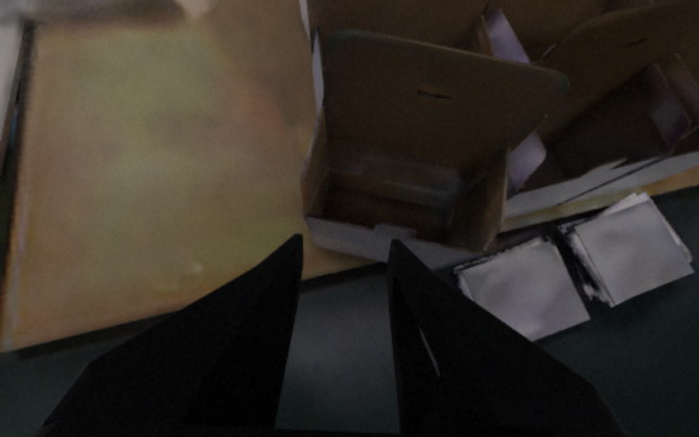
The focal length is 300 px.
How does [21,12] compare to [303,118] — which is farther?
[21,12]

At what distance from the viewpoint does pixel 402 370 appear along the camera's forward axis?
0.092 metres

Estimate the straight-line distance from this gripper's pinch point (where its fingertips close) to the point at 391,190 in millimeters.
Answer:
131

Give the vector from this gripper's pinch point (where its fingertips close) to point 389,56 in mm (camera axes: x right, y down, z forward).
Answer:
(18, -78, 3)

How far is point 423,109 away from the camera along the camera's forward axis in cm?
14.5

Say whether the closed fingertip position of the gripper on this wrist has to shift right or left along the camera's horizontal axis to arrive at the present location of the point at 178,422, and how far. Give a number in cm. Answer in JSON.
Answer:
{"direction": "left", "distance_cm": 2.1}

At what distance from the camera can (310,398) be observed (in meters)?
0.248

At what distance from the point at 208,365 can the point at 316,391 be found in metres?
0.237

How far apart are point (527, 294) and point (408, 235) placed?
0.568 ft

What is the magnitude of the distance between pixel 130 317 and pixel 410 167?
25.6 cm

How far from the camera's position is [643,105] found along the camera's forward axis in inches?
7.64

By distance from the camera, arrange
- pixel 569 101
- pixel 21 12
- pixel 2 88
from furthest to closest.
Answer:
pixel 21 12 > pixel 2 88 > pixel 569 101

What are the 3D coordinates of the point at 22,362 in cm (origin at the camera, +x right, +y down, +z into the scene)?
(-27.0, 11.9, 24.7)

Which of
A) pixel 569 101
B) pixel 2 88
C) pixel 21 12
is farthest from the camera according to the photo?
pixel 21 12

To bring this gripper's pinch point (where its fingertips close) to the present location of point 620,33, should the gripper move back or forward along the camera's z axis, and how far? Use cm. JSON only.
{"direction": "forward", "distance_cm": 1.8}

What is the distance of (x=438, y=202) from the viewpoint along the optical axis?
0.796ft

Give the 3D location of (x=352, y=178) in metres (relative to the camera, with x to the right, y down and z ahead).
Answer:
(0.003, -0.031, 0.233)

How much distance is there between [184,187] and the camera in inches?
11.02

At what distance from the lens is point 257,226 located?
273 mm

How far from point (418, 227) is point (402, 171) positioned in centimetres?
6.3

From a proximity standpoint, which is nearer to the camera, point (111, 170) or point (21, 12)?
point (111, 170)

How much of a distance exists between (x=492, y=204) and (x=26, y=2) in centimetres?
53.2

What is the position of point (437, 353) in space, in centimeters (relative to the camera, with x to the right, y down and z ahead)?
(1.8, 2.8, 6.2)

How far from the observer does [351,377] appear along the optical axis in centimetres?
25.3

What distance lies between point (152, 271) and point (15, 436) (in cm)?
15.5

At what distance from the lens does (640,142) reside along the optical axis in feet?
0.658

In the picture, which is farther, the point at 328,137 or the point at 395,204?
the point at 395,204
